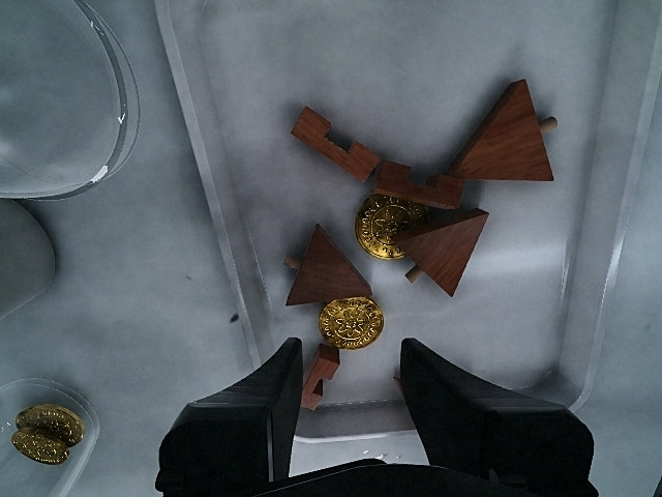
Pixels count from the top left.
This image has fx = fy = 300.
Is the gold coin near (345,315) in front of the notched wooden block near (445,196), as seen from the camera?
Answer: no
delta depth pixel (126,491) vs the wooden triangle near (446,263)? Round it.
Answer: 8 cm
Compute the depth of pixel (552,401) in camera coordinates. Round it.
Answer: 17 cm
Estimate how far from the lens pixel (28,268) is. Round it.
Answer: 14 cm
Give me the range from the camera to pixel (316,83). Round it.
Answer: 12 cm
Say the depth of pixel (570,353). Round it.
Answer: 16 cm
